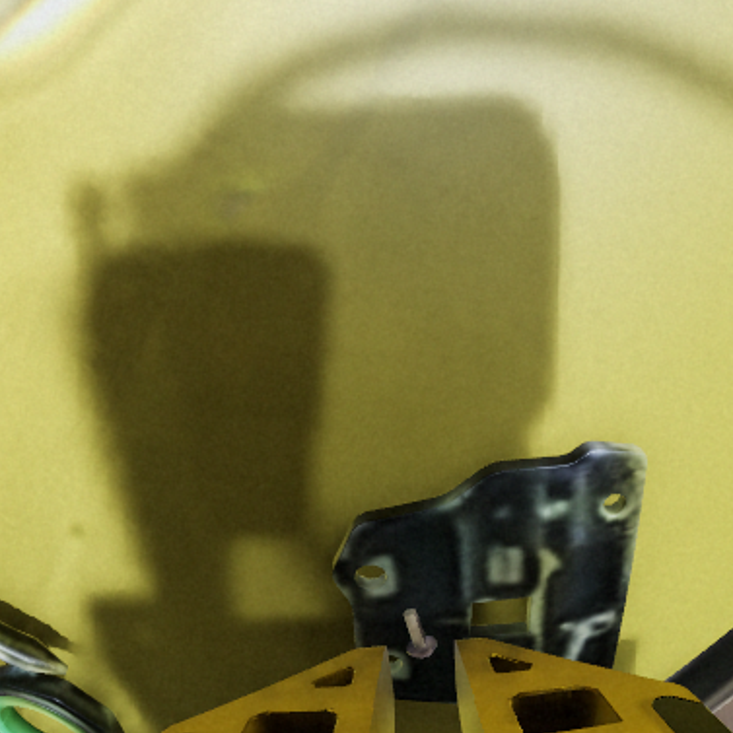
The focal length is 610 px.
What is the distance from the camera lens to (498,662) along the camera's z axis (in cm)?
7.5

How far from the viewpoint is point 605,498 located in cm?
8.6

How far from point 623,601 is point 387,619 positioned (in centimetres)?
4.2

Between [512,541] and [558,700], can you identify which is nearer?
[558,700]

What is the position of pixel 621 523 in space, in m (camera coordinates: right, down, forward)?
(0.040, 0.024, 0.088)

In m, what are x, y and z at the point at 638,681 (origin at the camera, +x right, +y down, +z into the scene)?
(0.033, 0.037, 0.061)

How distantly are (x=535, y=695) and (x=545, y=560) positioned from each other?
0.098 feet

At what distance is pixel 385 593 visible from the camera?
0.307 feet

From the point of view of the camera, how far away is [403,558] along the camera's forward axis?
9.1 cm

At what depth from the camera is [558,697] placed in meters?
0.063

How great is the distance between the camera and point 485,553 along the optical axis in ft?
0.296

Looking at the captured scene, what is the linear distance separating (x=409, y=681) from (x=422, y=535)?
0.034m

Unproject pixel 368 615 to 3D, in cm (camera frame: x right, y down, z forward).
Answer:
(0.0, 4.1, 9.5)

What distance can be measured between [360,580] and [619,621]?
1.87 inches

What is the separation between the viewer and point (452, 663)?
99mm

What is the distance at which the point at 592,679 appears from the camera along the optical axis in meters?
0.064

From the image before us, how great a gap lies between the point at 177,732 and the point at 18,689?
72mm

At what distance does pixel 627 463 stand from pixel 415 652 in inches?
1.81

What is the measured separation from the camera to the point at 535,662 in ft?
0.233
